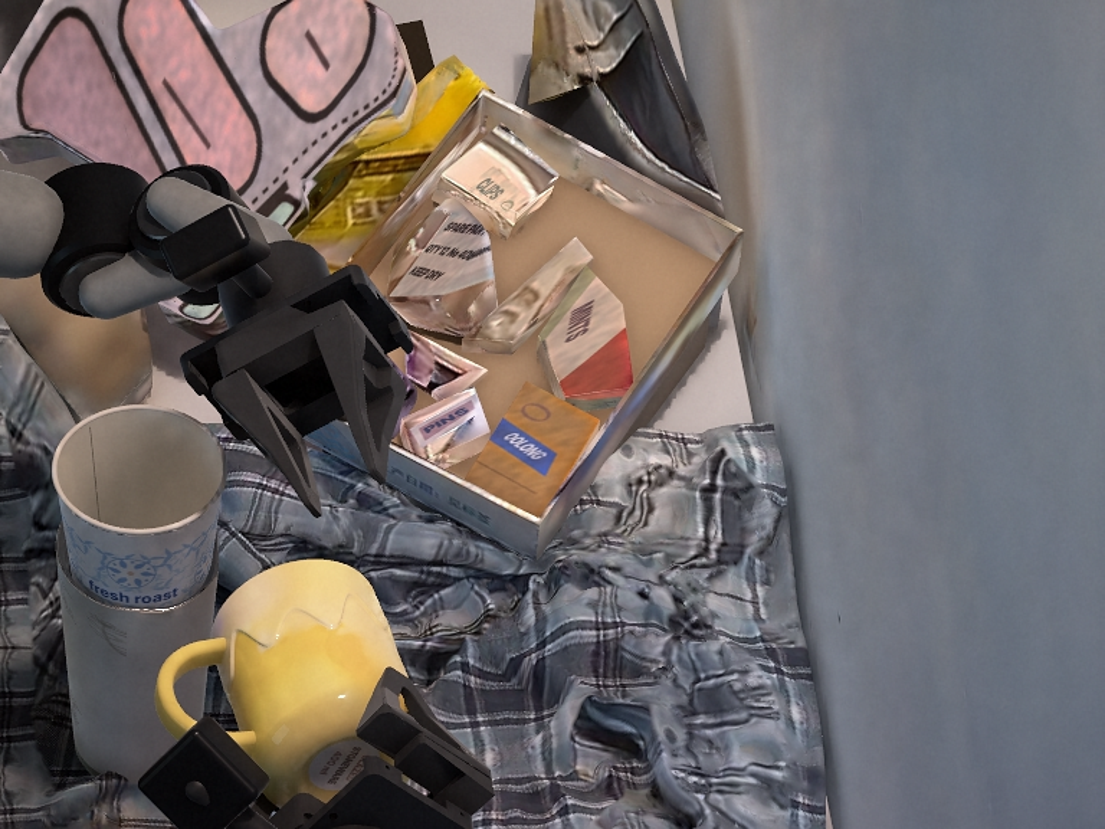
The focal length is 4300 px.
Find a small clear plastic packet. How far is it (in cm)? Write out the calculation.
Pixel: (452, 272)
Opposite edges: (401, 316), (488, 236)
Apparent size = sqrt((488 - 401)**2 + (316 - 236)**2) = 118 px
Real size ~ 7.0 cm
Distance from the camera = focal length * real size / apparent size = 4300 * 7.0 / 118 = 255.1 cm
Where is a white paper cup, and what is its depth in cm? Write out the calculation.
Pixel: (125, 464)
Opposite edges: (139, 404), (139, 608)
Apparent size = 608 - 404 = 204 px
Real size ~ 10.5 cm
Distance from the camera = focal length * real size / apparent size = 4300 * 10.5 / 204 = 221.3 cm
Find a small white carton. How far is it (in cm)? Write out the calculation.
Pixel: (508, 180)
Opposite edges: (461, 156), (529, 217)
Apparent size = sqrt((529 - 461)**2 + (217 - 156)**2) = 91 px
Real size ~ 5.4 cm
Distance from the camera = focal length * real size / apparent size = 4300 * 5.4 / 91 = 255.2 cm
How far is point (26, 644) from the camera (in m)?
2.376
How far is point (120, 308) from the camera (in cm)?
219.2
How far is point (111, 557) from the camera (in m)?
2.164
